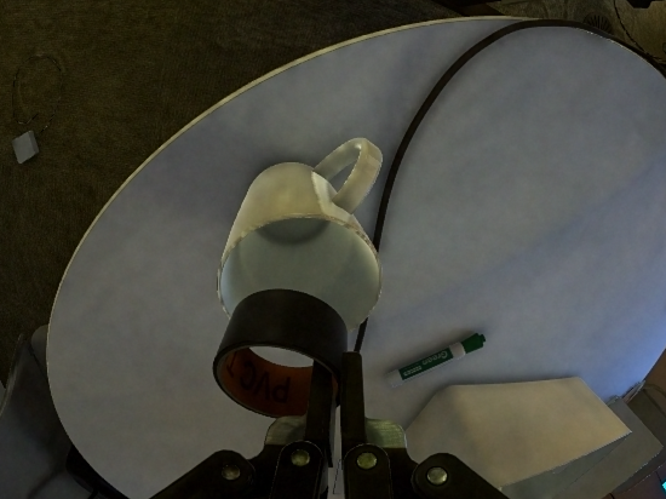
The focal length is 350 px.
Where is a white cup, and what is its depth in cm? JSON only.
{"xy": [300, 239], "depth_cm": 26.5}
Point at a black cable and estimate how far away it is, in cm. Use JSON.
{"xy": [555, 22], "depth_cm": 21.3}
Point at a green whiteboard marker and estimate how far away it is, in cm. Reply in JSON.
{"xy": [440, 357], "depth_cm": 35.7}
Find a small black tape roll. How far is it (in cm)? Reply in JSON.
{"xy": [268, 393], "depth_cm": 12.8}
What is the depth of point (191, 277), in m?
0.27
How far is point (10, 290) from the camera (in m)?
0.91
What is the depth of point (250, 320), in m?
0.11
